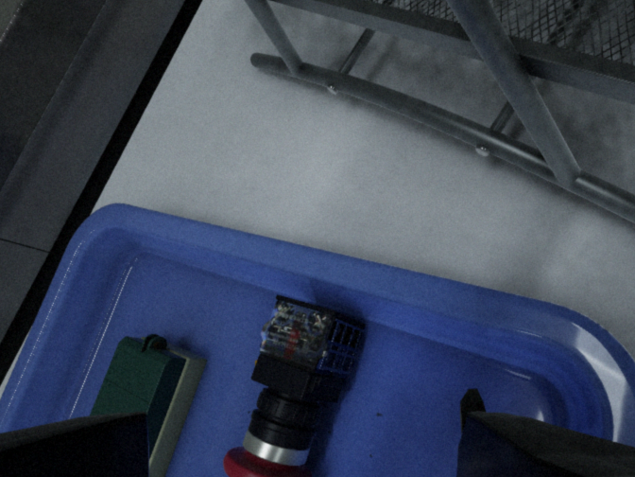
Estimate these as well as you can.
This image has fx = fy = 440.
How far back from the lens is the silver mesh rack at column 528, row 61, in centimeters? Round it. 13 centimeters.
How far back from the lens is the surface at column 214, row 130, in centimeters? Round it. 32 centimeters.
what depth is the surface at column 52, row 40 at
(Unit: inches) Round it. 12 inches.
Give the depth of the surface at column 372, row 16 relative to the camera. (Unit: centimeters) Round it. 17 centimeters.
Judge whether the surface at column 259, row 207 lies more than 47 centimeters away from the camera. No.
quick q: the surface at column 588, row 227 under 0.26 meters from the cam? Yes.
